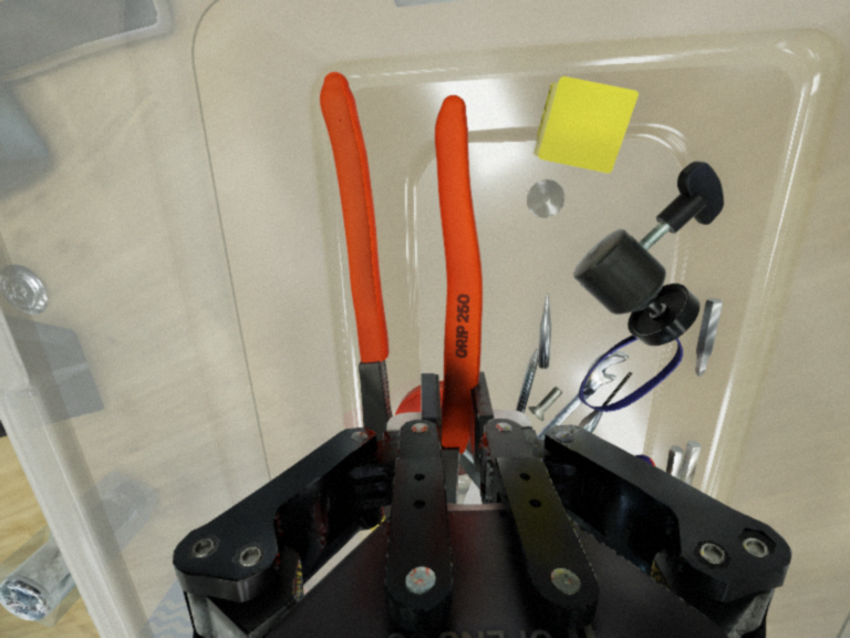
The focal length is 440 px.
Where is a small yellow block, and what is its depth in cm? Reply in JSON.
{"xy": [567, 123], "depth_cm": 16.3}
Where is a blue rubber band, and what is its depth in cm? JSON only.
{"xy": [659, 378], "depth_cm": 21.6}
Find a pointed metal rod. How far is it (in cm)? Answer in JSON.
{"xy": [522, 394], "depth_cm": 23.0}
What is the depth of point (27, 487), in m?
0.33
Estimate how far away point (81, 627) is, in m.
0.39
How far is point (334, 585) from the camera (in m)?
0.09
